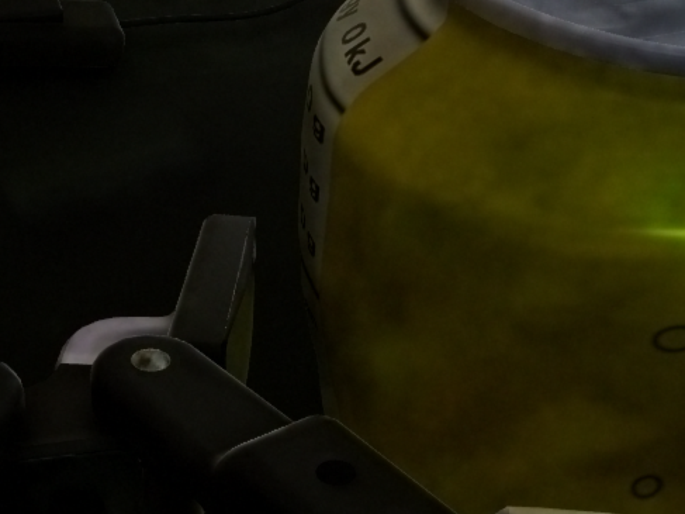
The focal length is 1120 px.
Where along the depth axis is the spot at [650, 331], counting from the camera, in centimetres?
I'd estimate 12.1 centimetres.
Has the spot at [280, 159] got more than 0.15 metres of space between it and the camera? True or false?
true
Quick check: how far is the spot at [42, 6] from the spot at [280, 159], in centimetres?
The distance is about 8.2 centimetres.
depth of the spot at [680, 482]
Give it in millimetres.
About 138 millimetres.
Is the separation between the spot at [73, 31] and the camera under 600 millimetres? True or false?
true
